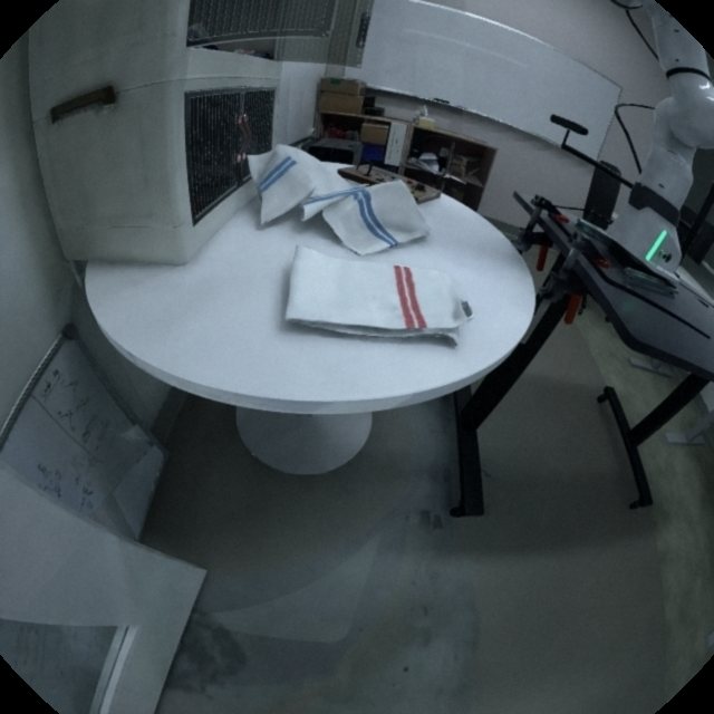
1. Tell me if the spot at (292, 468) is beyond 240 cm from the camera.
nope
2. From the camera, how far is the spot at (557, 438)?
about 120.9 cm
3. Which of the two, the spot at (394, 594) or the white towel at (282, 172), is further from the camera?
the spot at (394, 594)
